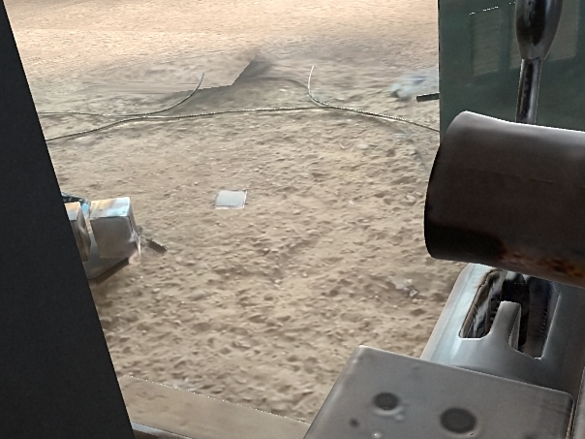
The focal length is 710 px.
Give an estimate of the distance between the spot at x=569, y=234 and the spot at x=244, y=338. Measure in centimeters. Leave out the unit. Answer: 136
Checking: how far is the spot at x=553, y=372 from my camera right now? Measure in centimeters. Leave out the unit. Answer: 27
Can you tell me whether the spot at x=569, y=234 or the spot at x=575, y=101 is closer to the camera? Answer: spot at x=569, y=234
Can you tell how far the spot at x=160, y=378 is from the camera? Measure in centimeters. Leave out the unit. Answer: 137
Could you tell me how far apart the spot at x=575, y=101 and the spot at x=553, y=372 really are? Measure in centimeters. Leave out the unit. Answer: 142
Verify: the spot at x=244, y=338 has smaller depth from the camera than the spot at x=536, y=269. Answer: no
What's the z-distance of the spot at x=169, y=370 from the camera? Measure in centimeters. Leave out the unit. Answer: 139
